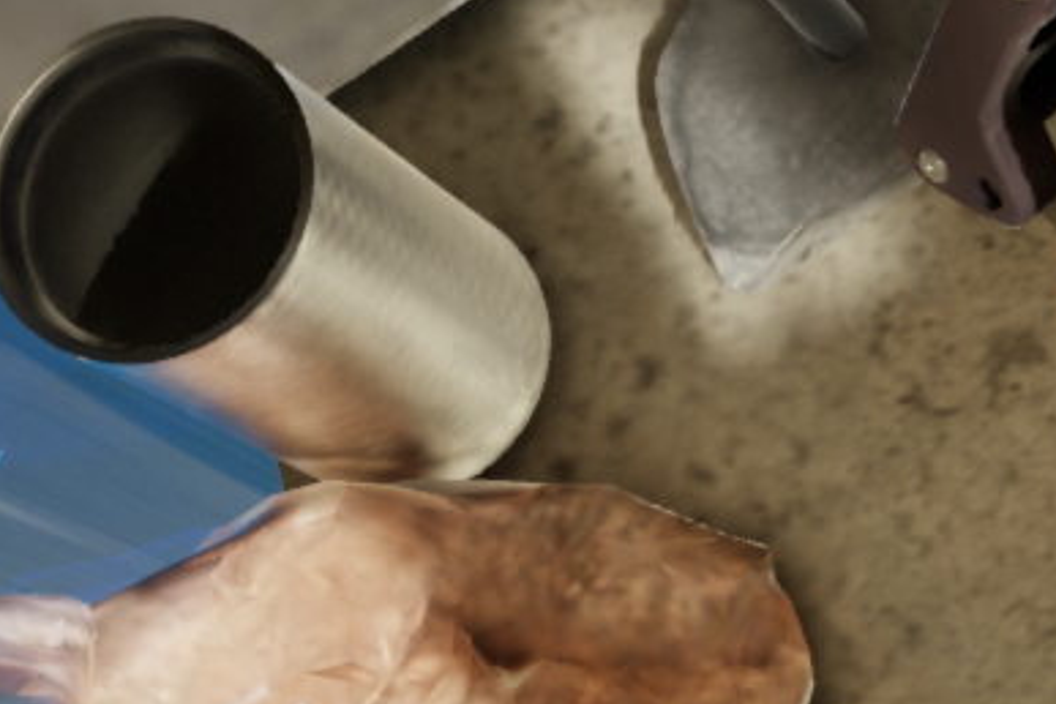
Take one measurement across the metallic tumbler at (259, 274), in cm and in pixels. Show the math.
Actual span ≈ 7.9 cm
Edge pixels: (189, 414), (342, 112)
Span in the image = √((342 − 189)² + (414 − 112)²) = 339 px
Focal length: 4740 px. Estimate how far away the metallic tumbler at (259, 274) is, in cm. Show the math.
Depth = focal length × actual span / span in the image = 4740 × 7.9 / 339 = 110.5 cm
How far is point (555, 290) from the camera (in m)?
1.208
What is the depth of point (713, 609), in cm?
115.3
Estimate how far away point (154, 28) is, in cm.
104.2
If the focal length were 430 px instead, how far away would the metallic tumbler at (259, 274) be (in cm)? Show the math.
Depth = focal length × actual span / span in the image = 430 × 7.9 / 339 = 10.0 cm
